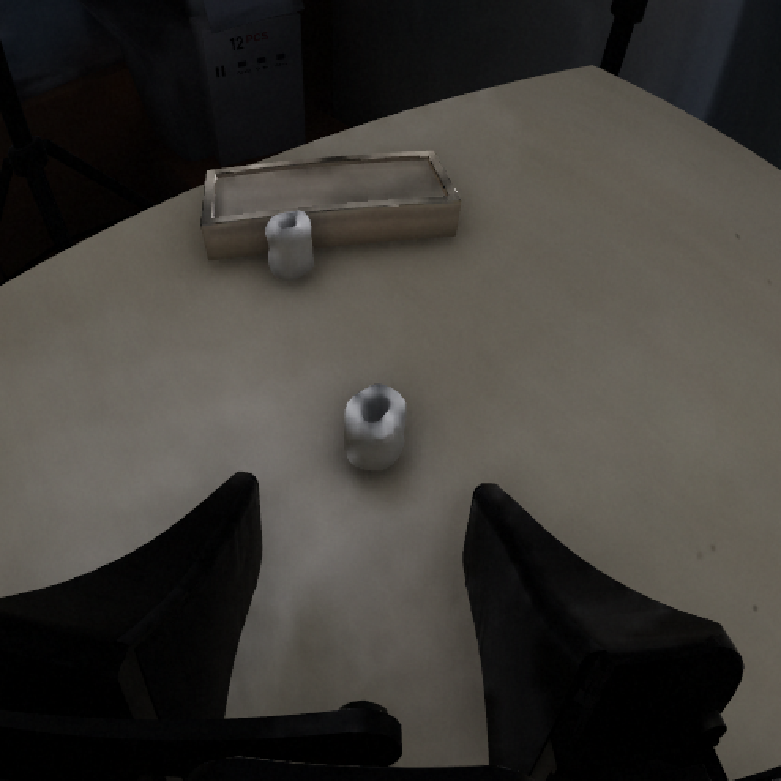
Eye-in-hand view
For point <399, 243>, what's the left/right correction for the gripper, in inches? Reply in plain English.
The horizontal offset in the image from the tool tip to point <399, 243> is 0.5 in right.
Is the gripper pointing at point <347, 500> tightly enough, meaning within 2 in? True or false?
true
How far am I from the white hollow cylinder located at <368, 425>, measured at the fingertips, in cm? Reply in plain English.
The gap from the gripper tips to the white hollow cylinder located at <368, 425> is around 3.7 cm.
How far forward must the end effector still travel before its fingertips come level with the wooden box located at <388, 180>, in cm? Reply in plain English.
The axial distance from the jaws to the wooden box located at <388, 180> is 15.6 cm.
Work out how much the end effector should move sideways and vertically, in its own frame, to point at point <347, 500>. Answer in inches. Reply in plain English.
Aligning the claw with point <347, 500> in the tool frame takes 0.2 in left and 0.9 in down.
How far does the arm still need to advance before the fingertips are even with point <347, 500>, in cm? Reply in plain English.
The forward distance from the fingertips along the tool axis to point <347, 500> is 3.9 cm.
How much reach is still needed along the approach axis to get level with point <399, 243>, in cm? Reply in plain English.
In the pointing direction, the distance still to close between the jaws and point <399, 243> is 14.4 cm.
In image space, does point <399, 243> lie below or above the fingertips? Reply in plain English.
Point <399, 243> appears above the fingertips in the image.
